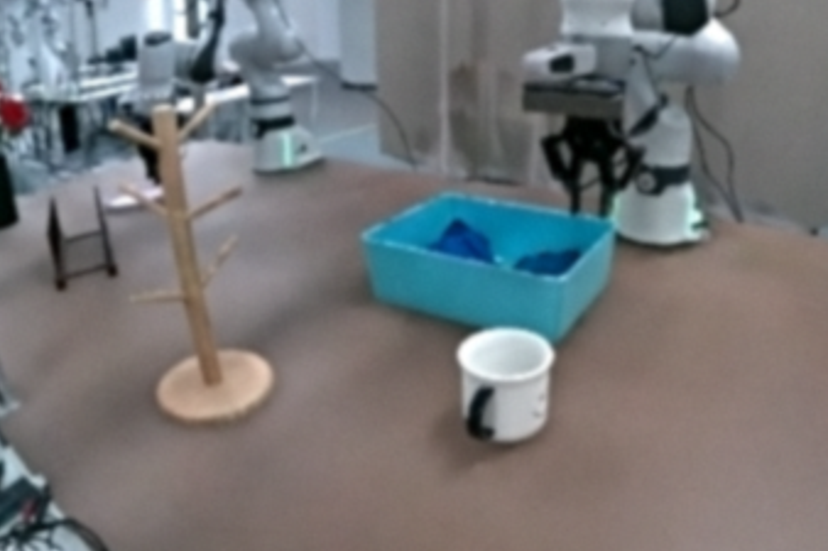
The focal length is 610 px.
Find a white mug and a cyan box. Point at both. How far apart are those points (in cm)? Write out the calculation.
White mug: pixel (505, 388), depth ≈ 57.5 cm
Cyan box: pixel (545, 304), depth ≈ 76.6 cm
Gap in the image plane ≈ 7.8 cm
Depth gap = 76.6 - 57.5 = 19.1 cm
Straight-line distance = √(gap in the image plane² + depth gap²) = √(7.8² + 19.1²) = 20.6 cm
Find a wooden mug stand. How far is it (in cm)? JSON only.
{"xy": [192, 388], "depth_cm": 65.0}
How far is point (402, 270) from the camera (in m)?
0.86
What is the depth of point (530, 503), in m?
0.53
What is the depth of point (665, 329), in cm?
82.3
